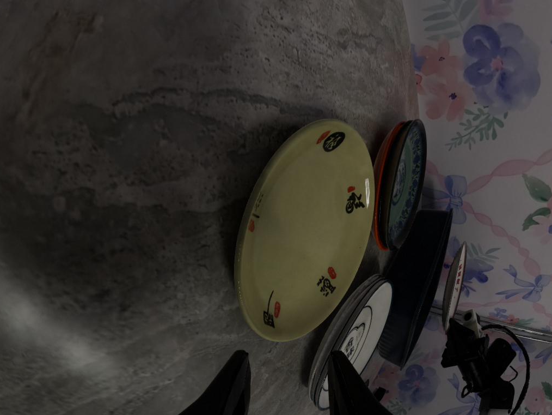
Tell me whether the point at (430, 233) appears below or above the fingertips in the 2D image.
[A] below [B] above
[B]
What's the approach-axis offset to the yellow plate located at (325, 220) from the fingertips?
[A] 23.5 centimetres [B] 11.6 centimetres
[B]
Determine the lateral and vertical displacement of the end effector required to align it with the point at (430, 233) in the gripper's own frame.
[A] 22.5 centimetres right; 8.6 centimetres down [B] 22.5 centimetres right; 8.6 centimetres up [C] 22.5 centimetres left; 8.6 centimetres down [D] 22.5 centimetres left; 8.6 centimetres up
[A]
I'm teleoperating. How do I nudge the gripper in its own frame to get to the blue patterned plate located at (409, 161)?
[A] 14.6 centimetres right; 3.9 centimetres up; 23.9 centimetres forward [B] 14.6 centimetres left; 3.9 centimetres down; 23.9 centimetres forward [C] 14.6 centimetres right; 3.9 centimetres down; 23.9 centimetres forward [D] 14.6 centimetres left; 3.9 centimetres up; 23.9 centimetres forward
[A]
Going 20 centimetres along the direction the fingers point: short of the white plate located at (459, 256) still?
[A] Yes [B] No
[A]
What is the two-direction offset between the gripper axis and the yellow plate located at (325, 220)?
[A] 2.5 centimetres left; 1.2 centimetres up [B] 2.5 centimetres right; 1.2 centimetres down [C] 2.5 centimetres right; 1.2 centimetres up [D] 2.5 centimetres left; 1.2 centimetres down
[C]
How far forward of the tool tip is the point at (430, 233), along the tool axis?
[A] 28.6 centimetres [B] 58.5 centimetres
[A]
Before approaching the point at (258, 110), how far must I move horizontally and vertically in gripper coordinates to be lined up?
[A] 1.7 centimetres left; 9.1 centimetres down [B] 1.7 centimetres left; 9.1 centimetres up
[B]
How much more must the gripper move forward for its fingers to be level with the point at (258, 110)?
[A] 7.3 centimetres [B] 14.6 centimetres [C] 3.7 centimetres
[A]
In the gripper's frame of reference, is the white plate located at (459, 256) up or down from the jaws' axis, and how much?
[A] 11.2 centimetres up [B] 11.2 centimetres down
[B]
